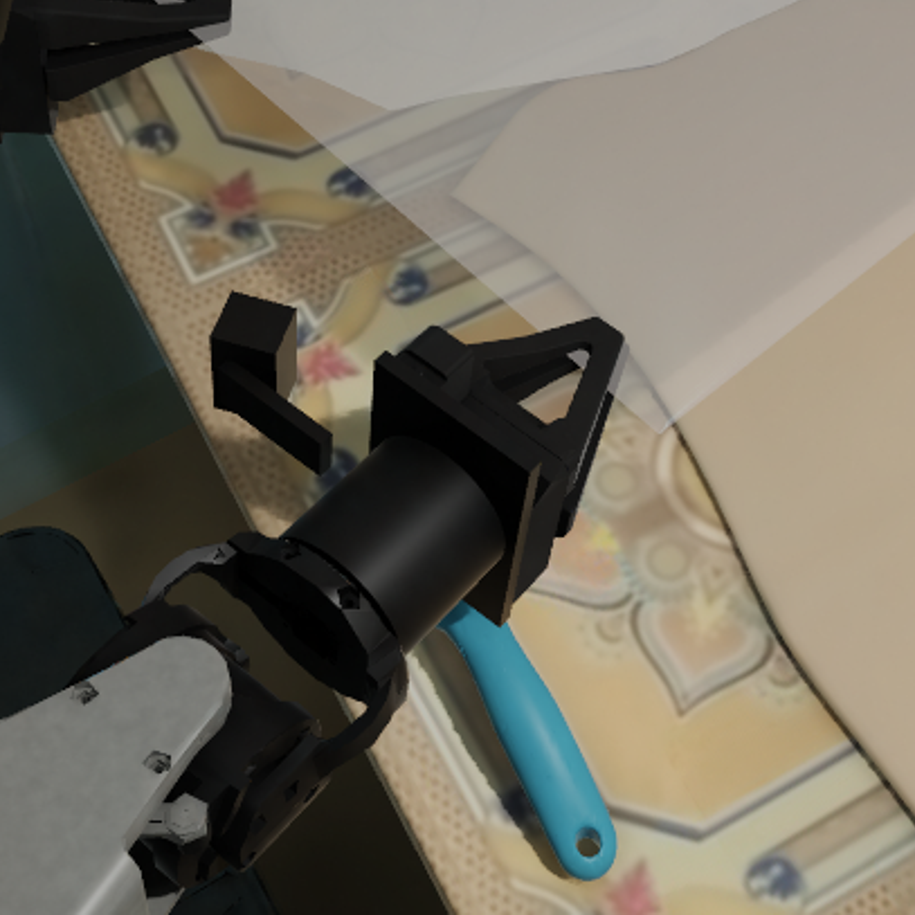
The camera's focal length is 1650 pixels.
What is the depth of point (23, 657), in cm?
120.1
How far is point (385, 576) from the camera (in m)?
0.519
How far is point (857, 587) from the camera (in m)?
0.690
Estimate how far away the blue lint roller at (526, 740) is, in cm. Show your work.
True span ≈ 2.7 cm
Edge pixels: (503, 752), (566, 720)
Span in pixels = sqrt((566 - 503)^2 + (752 - 720)^2) = 71 px
Distance = focal length * true span / span in pixels = 1650 * 2.7 / 71 = 62.7 cm
